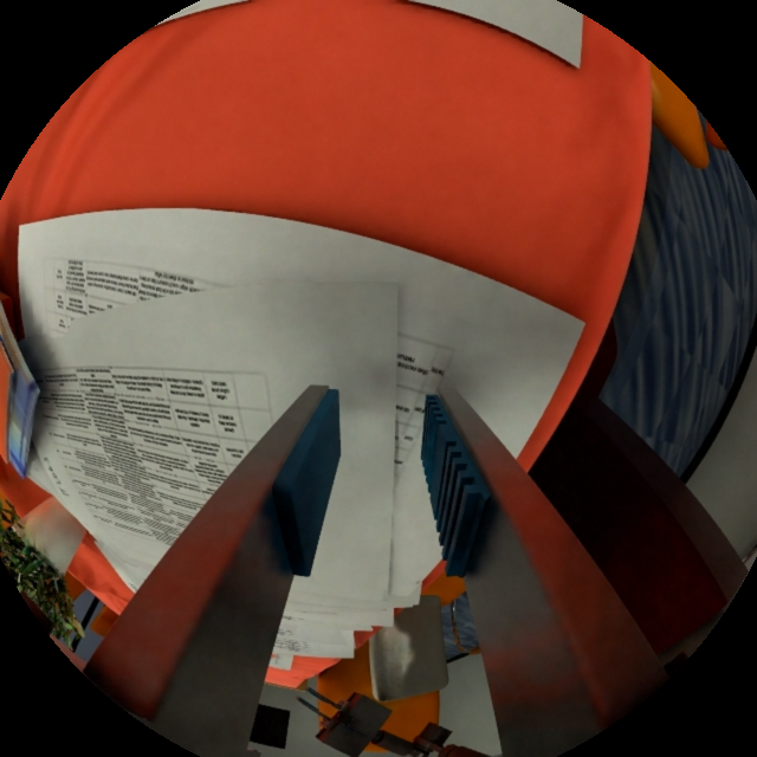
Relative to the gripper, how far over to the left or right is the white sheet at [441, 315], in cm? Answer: Right: 2 cm.
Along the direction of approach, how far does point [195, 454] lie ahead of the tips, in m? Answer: 0.03 m.
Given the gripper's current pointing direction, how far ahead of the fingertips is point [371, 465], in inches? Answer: 1 in.
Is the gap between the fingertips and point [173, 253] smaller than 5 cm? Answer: No.
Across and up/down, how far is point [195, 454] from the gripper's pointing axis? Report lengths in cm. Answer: Left: 9 cm / down: 3 cm.
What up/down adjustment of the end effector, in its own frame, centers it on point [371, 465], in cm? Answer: Down: 3 cm.
